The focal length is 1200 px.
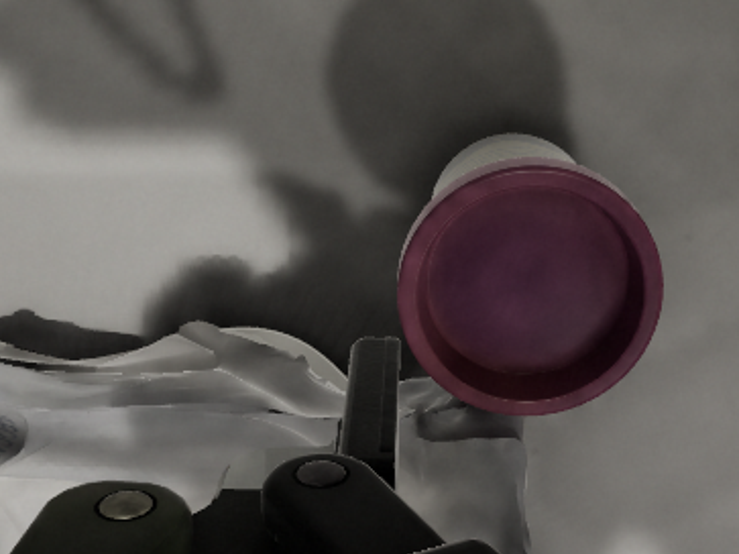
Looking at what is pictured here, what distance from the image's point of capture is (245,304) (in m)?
0.29

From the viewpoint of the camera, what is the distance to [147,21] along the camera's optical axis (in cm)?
26.7

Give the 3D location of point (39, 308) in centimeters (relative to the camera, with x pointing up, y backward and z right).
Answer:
(-0.8, -29.1, -7.8)

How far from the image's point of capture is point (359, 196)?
27.8cm

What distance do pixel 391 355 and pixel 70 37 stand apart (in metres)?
0.15

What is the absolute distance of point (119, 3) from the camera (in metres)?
0.27

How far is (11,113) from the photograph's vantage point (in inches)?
10.83

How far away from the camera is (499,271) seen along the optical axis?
0.23 m

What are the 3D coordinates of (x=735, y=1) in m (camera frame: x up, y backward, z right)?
(0.060, -0.260, 0.080)

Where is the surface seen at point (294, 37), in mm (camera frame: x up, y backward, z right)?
(52, -267, -16)

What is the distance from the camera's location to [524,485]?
237mm

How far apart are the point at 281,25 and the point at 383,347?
0.13 m

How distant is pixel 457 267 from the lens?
23.2 cm

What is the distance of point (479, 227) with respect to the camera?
22.9 centimetres
